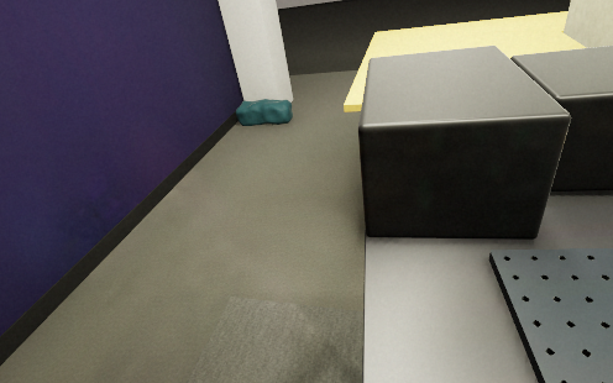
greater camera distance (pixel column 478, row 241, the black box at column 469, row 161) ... Pixel column 478, row 241.
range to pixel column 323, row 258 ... 1682 millimetres.
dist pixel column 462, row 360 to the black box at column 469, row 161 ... 183 millimetres.
